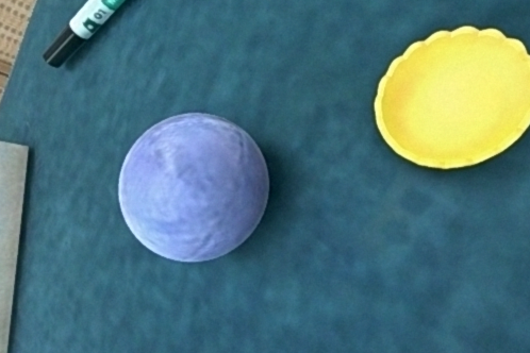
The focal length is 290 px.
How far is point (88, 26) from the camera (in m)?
0.224
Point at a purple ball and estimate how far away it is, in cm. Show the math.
Location: (200, 163)
Edge pixels: (119, 187), (268, 187)
Size in pixels = 268 - 119 = 149 px
True size: about 5.6 cm
Distance = focal length * true size / size in pixels = 290 * 5.6 / 149 = 10.9 cm
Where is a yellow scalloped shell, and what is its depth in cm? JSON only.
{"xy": [427, 100], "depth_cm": 11.5}
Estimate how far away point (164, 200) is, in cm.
9.9
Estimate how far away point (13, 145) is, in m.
0.260
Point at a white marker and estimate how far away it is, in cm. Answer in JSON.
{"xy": [88, 21], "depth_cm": 22.1}
